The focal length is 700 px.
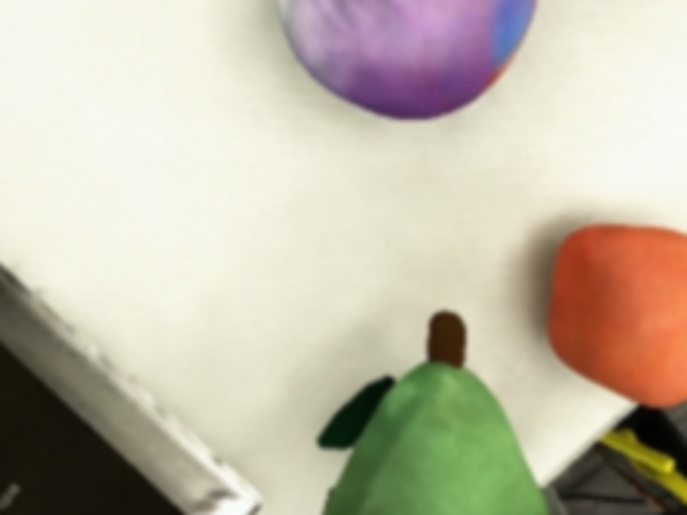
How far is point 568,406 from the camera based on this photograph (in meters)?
0.229

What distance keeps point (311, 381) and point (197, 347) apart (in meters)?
0.039

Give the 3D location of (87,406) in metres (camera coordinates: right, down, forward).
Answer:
(-0.083, 0.049, 0.243)

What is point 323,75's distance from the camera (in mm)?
175

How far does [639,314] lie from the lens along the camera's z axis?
17.1cm

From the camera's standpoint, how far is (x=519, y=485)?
17.3cm

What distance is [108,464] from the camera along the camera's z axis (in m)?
0.245

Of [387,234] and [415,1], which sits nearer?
[415,1]

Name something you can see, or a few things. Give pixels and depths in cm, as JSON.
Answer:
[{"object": "orange-red toy", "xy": [602, 326], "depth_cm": 17.8}, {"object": "purple plush fruit", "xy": [430, 4], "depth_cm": 15.3}]

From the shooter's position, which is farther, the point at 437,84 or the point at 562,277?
the point at 562,277

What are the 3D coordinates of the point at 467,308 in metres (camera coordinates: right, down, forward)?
(0.042, 0.017, 0.228)

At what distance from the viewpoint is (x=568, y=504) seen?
1.146 meters

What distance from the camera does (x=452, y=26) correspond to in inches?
6.14

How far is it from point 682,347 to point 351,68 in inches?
4.28

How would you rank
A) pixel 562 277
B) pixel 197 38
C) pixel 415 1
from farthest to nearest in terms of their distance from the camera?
pixel 197 38 > pixel 562 277 > pixel 415 1

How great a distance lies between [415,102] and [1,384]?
16.8cm

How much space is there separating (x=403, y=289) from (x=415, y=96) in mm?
76

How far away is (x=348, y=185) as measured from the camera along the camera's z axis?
0.227m
